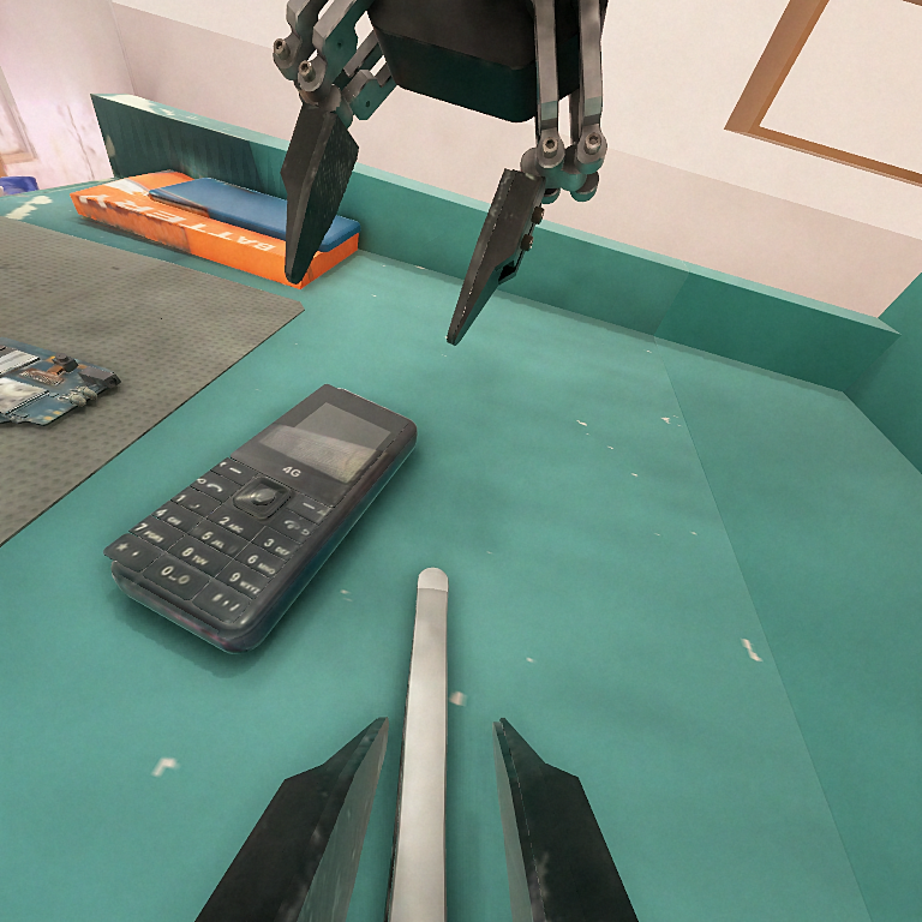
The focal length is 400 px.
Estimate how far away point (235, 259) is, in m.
0.318
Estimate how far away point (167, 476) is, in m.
0.172
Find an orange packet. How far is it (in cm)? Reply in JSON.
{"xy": [256, 255], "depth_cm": 31.5}
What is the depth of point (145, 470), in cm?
17.1
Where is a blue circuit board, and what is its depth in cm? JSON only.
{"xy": [35, 385], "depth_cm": 18.7}
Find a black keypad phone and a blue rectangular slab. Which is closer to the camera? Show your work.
Black keypad phone: pixel (280, 478), depth ≈ 16.3 cm
Blue rectangular slab: pixel (205, 197), depth ≈ 34.8 cm
Depths: 16.3 < 34.8
Closer: black keypad phone
